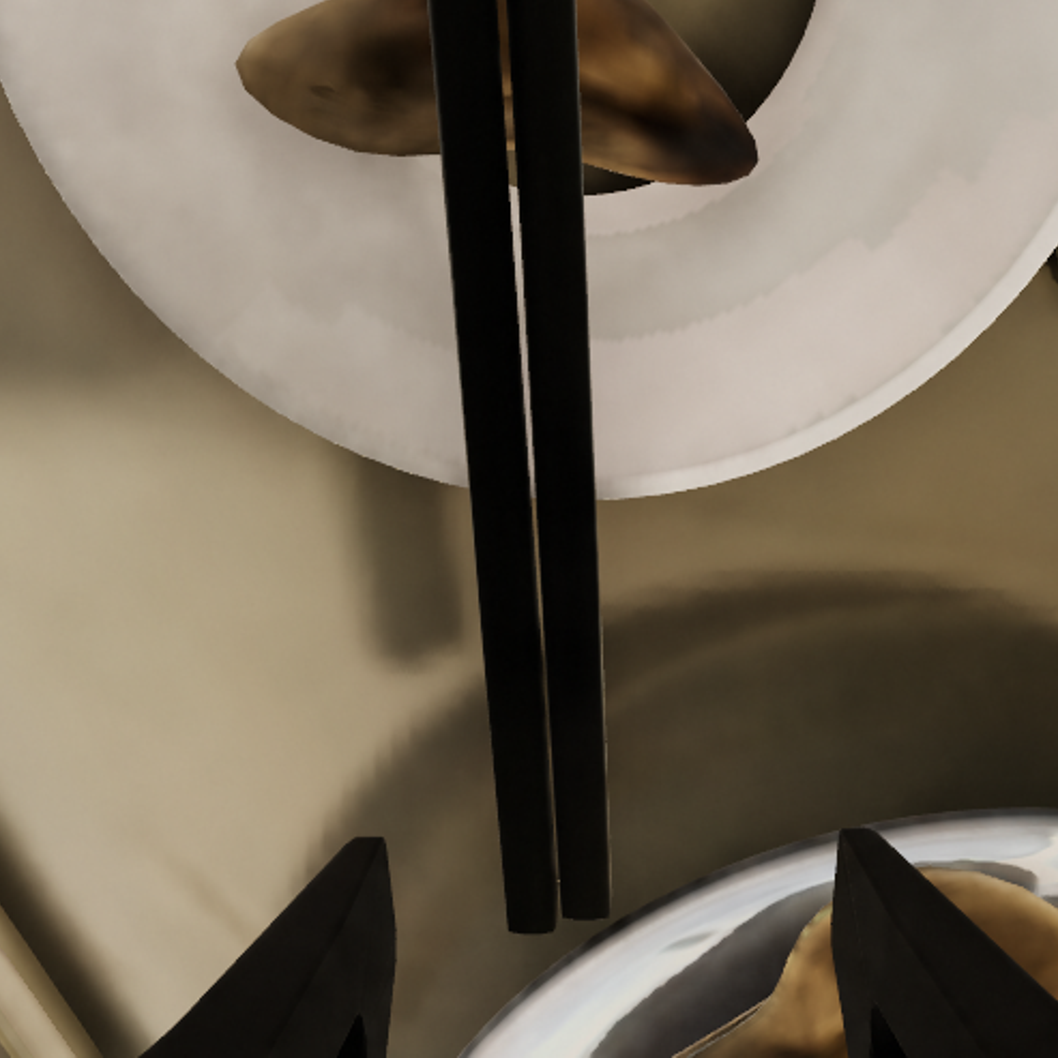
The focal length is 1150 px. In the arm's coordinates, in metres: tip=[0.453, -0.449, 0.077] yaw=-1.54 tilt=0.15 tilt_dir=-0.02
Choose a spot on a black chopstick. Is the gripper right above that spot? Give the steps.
Black chopstick: at (539, 11)
Spot straight below the gripper: (599, 597)
Offset right in the picture ≈ -0.005 m
Offset up in the picture ≈ 0.078 m
Picture right, in the arm's axes = (cos(yaw), sin(yaw)) = (cos(-1.54), sin(-1.54)) = (0.031, -1.000)
Picture up, in the arm's axes = (-sin(yaw), cos(yaw)) = (1.000, 0.031)
Move = offset right × picture right + offset up × picture up = -0.005 × (0.031, -1.000) + 0.078 × (1.000, 0.031) = (0.078, 0.007) m
Target = tip + move = (0.453, -0.449) + (0.078, 0.007) = (0.531, -0.442) m
Distance to move = √(0.078² + 0.007²) = 0.078 m
Lined up (within 0.02 m)? 0.078 ≥ 0.02, so no
